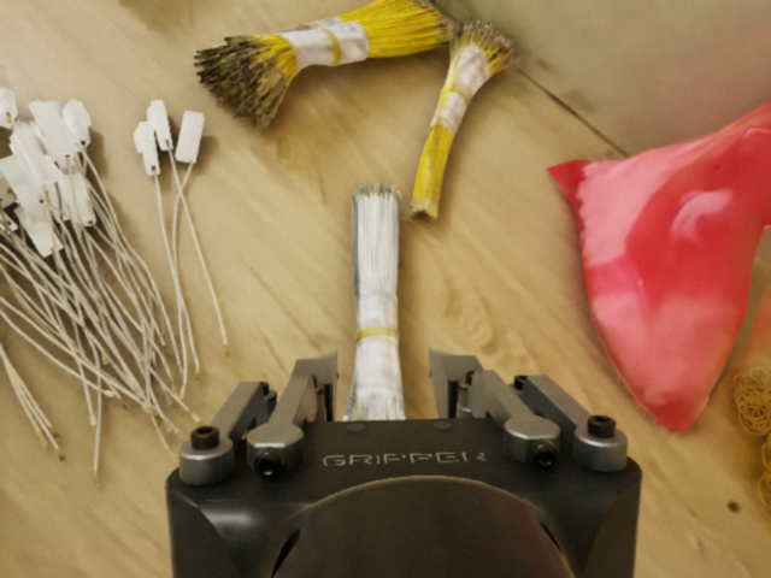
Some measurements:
the red plastic bag at pixel [647, 234] left-right offset from the jaws ... 12.0 centimetres right.
Gripper-view vertical move to the red plastic bag at pixel [647, 234] ... Up.
the white plastic connector at pixel [57, 122] fingertip range ... 17.9 centimetres.
depth reading for the red plastic bag at pixel [647, 234] ... 26.7 centimetres.
required vertical TCP shift to pixel [224, 86], wrist frame ... 11.4 centimetres up.
up/down move to align with pixel [598, 281] (tool frame) ... 1.7 centimetres up.
pixel [411, 40] distance to camera ... 34.8 centimetres.
